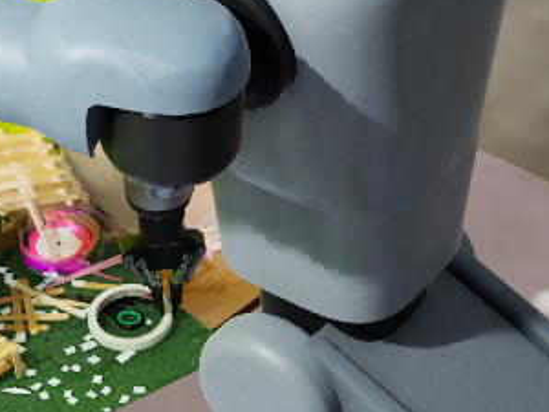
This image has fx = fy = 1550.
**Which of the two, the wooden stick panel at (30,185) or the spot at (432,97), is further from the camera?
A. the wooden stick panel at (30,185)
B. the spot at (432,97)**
A

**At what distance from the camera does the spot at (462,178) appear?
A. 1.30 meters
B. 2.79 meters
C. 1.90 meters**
A

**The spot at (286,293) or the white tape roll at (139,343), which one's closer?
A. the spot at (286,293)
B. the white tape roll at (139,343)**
A

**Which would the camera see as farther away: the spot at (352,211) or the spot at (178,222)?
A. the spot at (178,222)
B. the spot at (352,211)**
A

